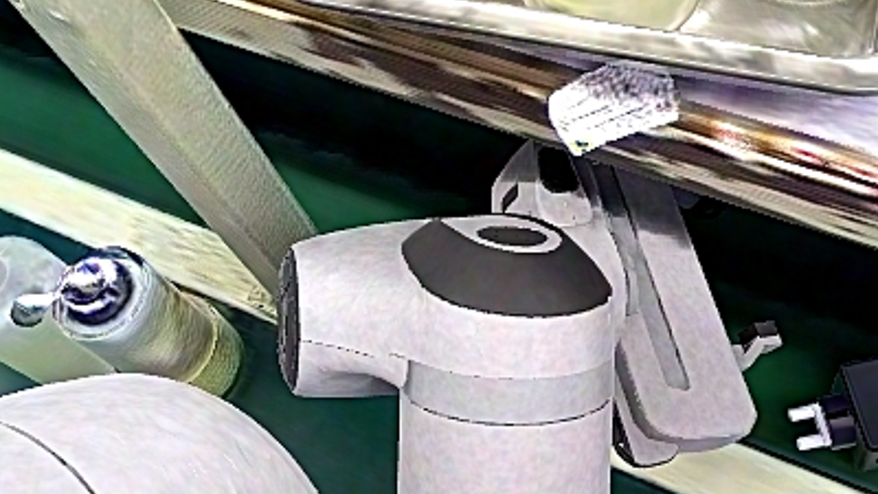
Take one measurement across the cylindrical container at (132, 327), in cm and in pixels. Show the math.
Actual size ≈ 7.1 cm
Edges: (114, 366), (159, 272)
Apparent size = √((159 - 114)² + (366 - 272)²) = 104 px
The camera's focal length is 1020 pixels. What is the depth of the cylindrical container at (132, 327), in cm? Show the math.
Depth = focal length · actual size / apparent size = 1020 · 7.1 / 104 = 69.6 cm
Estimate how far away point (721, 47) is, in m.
0.336
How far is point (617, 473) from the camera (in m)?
0.706
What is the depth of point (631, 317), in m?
0.567
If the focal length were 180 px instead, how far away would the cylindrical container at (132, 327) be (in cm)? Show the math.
Depth = focal length · actual size / apparent size = 180 · 7.1 / 104 = 12.3 cm
